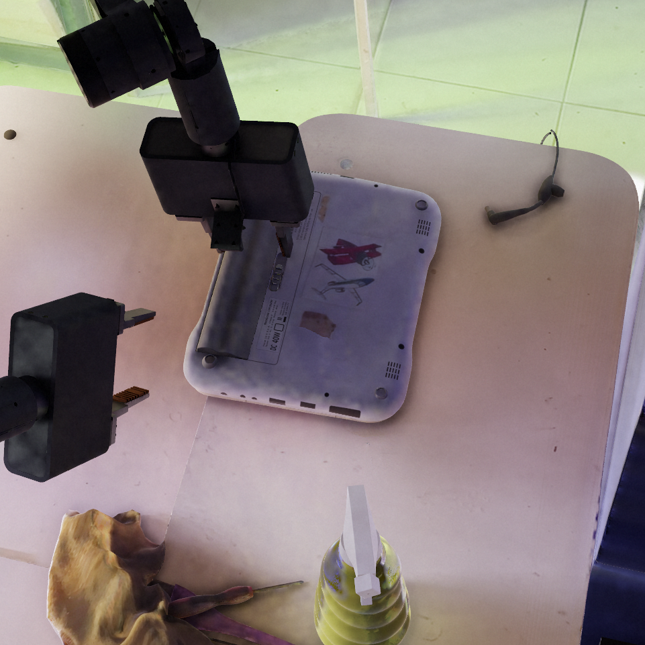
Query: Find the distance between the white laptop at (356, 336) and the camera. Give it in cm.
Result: 143 cm.
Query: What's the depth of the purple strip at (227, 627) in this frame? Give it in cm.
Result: 132 cm.
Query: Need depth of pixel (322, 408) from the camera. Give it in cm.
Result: 140 cm.
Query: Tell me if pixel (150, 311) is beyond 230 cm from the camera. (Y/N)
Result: N.
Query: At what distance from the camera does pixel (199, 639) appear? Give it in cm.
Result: 130 cm.
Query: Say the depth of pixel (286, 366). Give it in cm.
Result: 142 cm.
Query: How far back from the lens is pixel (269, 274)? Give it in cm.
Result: 147 cm.
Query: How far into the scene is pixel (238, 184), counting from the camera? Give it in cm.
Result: 133 cm.
